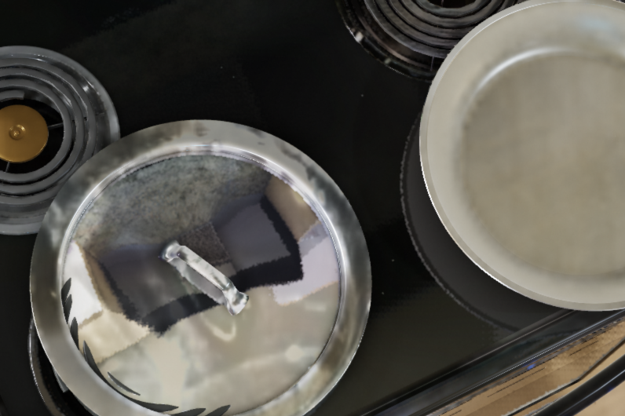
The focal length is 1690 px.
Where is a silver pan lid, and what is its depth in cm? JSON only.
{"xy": [250, 293], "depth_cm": 155.3}
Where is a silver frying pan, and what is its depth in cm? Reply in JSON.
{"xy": [567, 128], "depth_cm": 164.7}
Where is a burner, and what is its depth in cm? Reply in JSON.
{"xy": [17, 133], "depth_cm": 158.1}
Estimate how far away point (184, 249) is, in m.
1.522
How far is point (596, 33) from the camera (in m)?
1.666
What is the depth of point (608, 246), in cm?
161.8
